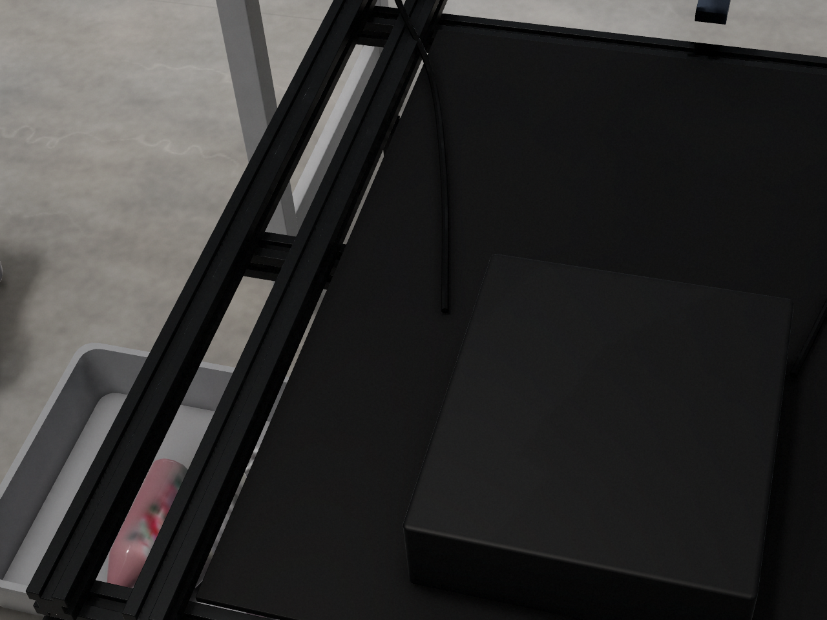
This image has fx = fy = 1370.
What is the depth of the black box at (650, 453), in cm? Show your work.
True size ≈ 23.0 cm
Edges: (436, 420), (773, 472)
Apparent size = √((773 − 436)² + (472 − 420)²) = 341 px
Depth = focal length × true size / apparent size = 1370 × 23.0 / 341 = 92.4 cm
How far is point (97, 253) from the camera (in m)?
2.219
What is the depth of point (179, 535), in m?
0.966
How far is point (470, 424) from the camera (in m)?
0.953
